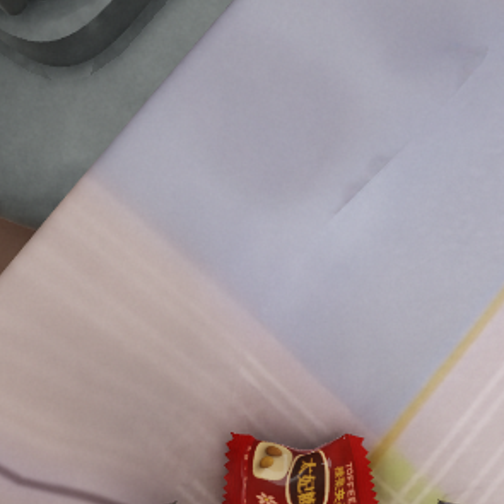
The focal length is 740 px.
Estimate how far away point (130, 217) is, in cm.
24.7
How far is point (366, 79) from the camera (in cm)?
25.2
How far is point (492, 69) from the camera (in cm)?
25.3
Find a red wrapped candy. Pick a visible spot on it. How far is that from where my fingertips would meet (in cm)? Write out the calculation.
Where the fingertips would meet: pixel (305, 503), depth ≈ 22.3 cm
Red wrapped candy: pixel (270, 470), depth ≈ 23.3 cm
Ahead = object depth − fingertip depth = 23.3 − 22.3 = 1.0 cm
Right of the fingertips ≈ -1.0 cm
Down from the fingertips ≈ -0.7 cm
Distance = √(ahead² + right² + down²) = √(1.0² + (-1.0)² + (-0.7)²) = 1.6 cm
